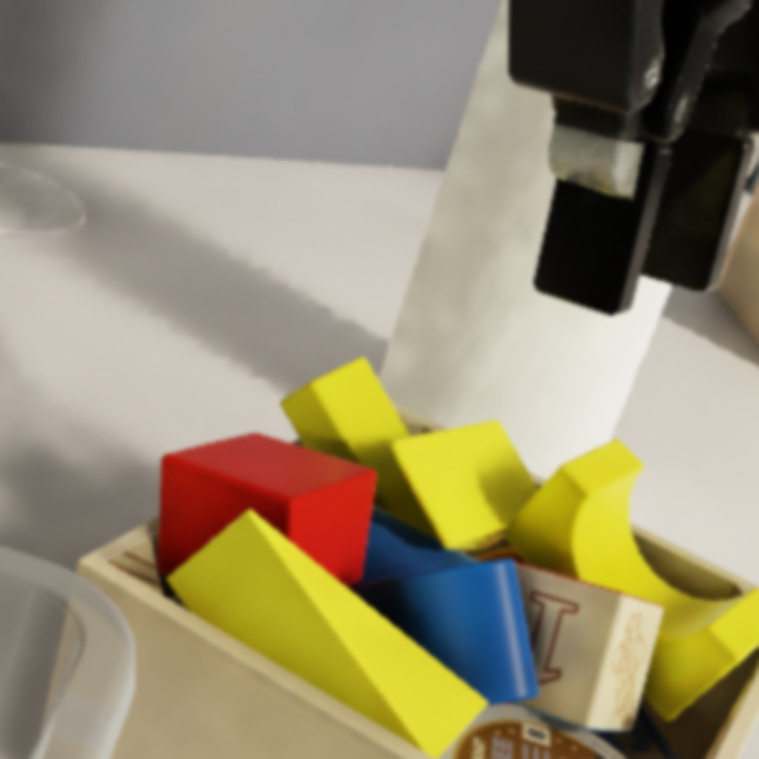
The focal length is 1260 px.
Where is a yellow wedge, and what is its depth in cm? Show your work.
Location: (261, 567)
Edges: (202, 546), (449, 746)
Apparent size = sqrt((449 - 202)**2 + (746 - 546)**2) = 318 px
Actual size ~ 6.2 cm
Depth = focal length * actual size / apparent size = 1260 * 6.2 / 318 = 24.6 cm
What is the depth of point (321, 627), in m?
0.24
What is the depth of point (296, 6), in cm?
71.1
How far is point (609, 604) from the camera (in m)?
0.27
